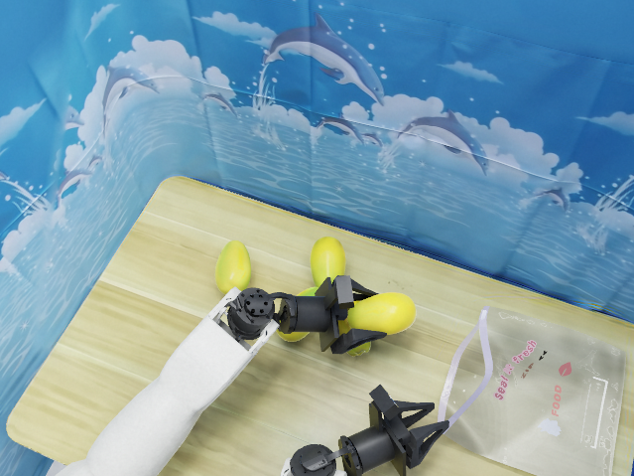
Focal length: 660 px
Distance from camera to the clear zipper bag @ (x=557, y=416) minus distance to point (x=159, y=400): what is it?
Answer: about 154 millimetres
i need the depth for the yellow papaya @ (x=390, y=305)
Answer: about 1044 millimetres
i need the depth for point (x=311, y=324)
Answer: about 1015 millimetres
